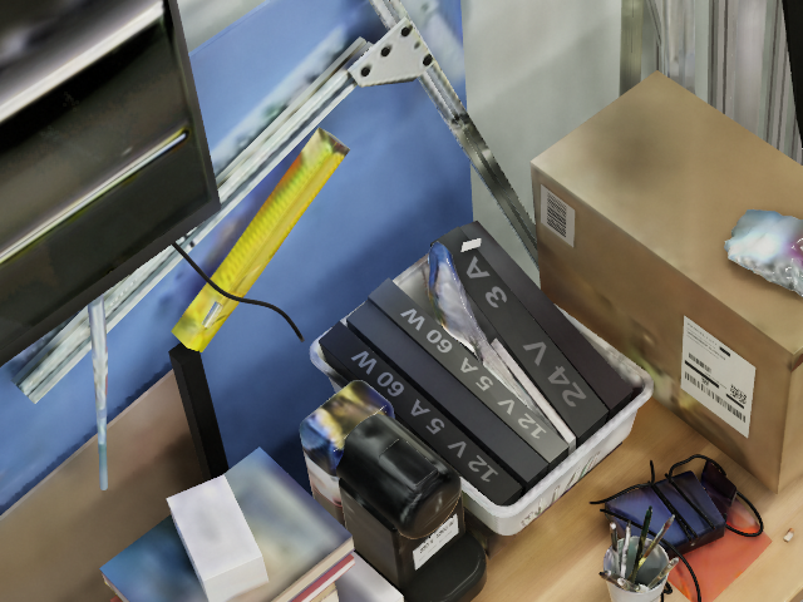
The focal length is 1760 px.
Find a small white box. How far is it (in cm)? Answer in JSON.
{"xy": [228, 556], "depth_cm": 192.1}
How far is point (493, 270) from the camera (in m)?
2.215
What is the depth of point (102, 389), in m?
2.058
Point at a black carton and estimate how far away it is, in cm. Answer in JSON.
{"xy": [617, 386], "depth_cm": 213.9}
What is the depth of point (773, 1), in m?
3.049
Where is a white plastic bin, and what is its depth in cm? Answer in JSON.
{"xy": [508, 514], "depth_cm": 203.7}
